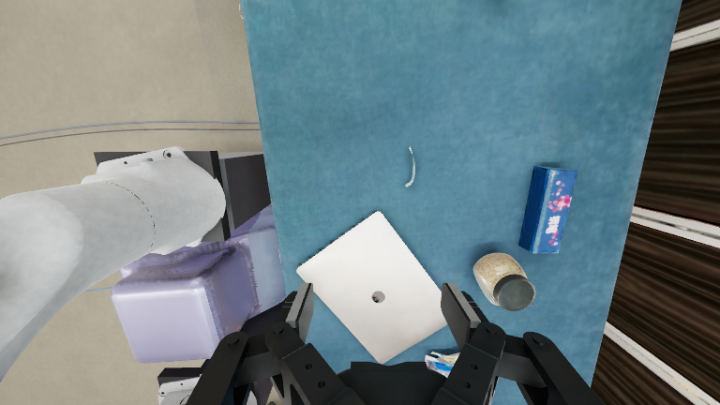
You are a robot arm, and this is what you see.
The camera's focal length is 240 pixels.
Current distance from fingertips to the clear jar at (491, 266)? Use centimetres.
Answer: 35.6 cm.
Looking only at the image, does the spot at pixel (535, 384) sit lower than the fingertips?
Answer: Yes.
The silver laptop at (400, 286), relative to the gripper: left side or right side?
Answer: Right.
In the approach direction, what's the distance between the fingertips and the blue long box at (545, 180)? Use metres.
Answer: 0.275 m.
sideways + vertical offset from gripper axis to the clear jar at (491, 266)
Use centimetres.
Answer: 22.8 cm right / 11.9 cm down.
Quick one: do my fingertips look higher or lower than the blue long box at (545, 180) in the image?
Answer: Lower.
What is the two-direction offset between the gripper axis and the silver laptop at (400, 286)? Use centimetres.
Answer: 7.3 cm right / 19.0 cm down.
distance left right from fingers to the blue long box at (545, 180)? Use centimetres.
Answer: 31.8 cm right.
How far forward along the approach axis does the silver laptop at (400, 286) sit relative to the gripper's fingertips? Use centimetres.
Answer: 29.3 cm.
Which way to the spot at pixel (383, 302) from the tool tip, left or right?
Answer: Right.
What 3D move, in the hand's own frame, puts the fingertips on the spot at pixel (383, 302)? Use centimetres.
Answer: 3.9 cm right / 22.8 cm down / 29.2 cm forward.
